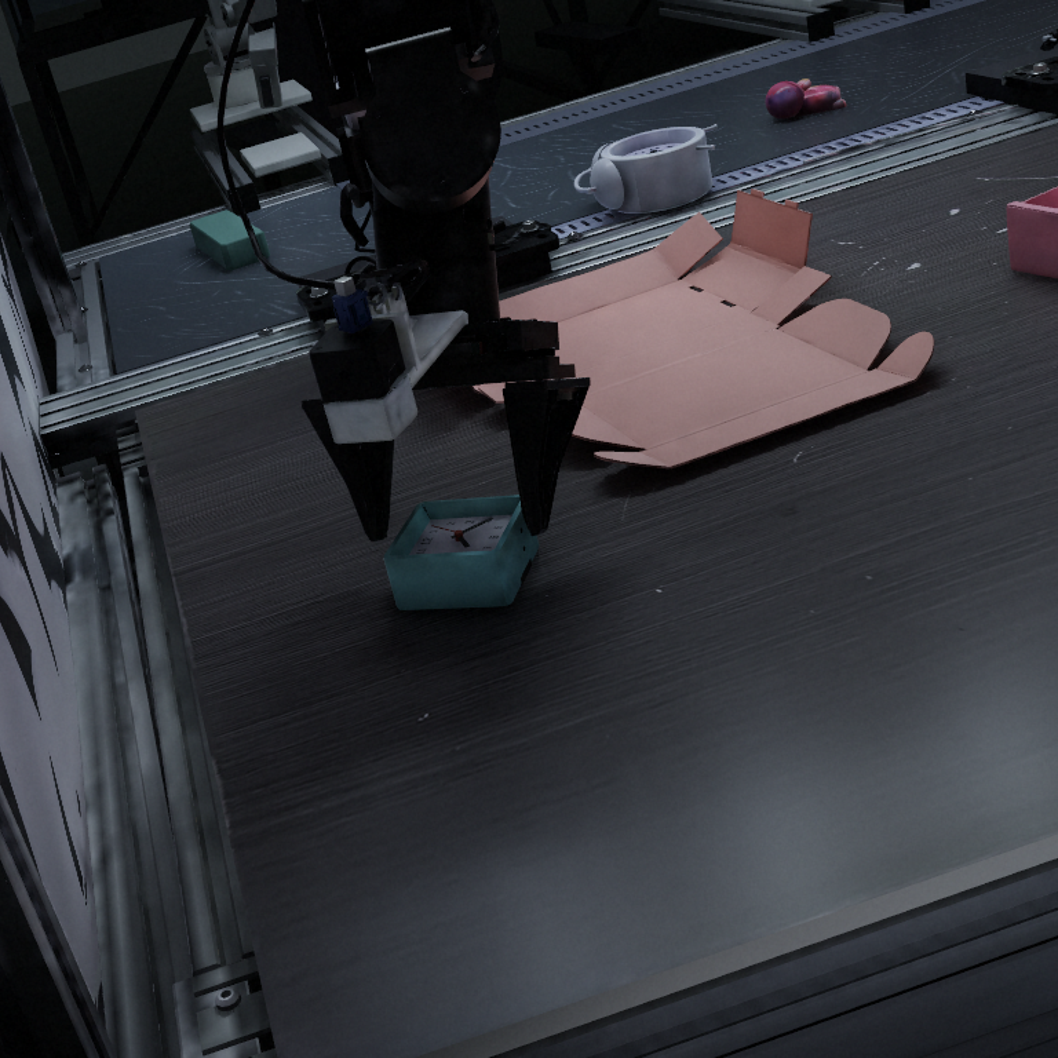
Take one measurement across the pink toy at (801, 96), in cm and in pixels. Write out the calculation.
True size ≈ 6.7 cm
Opposite edges: (766, 102), (840, 91)
Apparent size = √((840 - 766)² + (102 - 91)²) = 75 px
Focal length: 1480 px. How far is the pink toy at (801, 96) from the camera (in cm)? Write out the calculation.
Depth = focal length · true size / apparent size = 1480 · 6.7 / 75 = 132.2 cm
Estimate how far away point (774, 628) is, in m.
0.63
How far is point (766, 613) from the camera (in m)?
0.65
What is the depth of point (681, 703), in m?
0.60
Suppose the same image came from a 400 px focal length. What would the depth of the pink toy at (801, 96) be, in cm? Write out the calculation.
Depth = focal length · true size / apparent size = 400 · 6.7 / 75 = 35.7 cm
